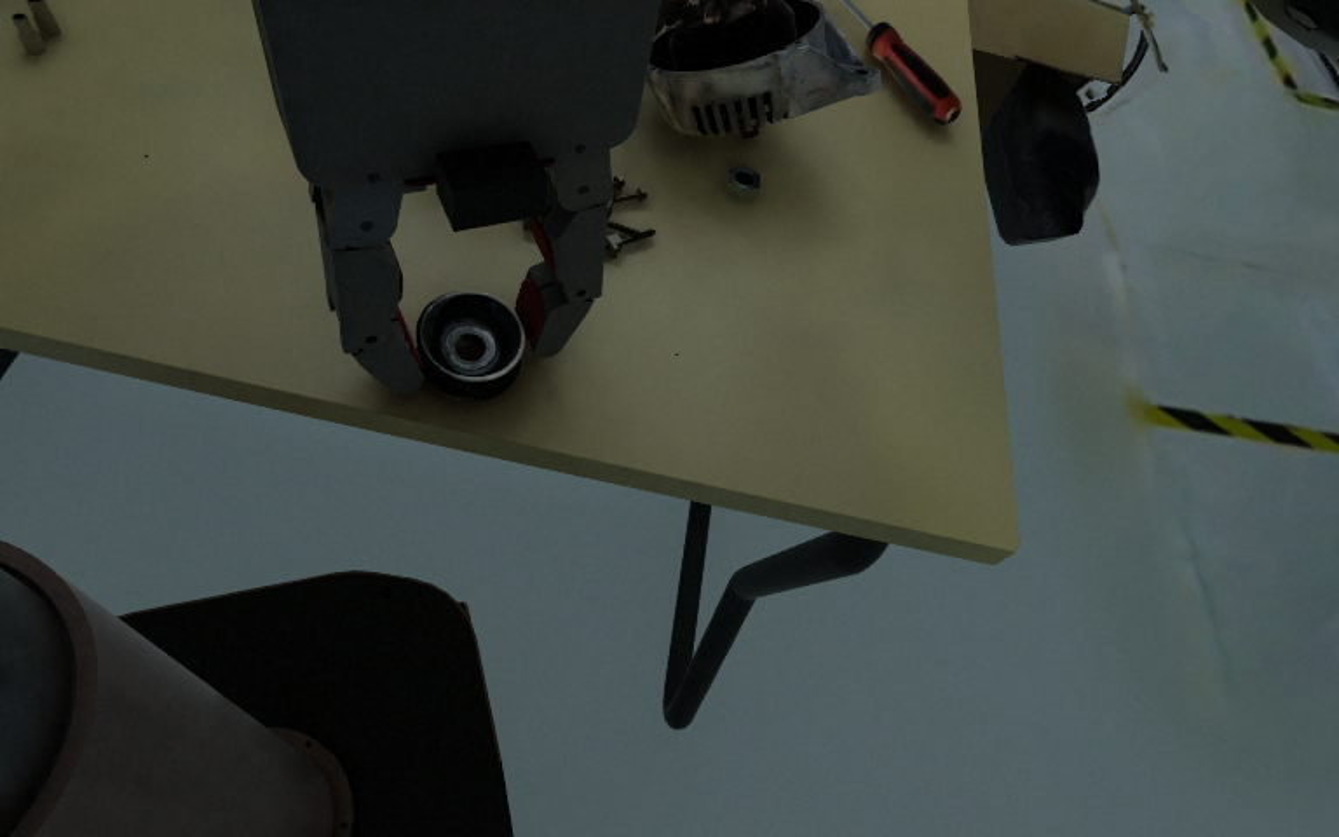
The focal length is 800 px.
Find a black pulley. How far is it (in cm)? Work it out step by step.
Location: (455, 330)
Opposite edges: (469, 289), (469, 400)
Apparent span = 400 - 289 = 111 px
Actual span ~ 6.6 cm
Distance from the camera = focal length * actual span / apparent span = 800 * 6.6 / 111 = 47.6 cm
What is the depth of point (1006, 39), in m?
1.030
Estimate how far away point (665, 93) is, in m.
0.573
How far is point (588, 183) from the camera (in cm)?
38.1
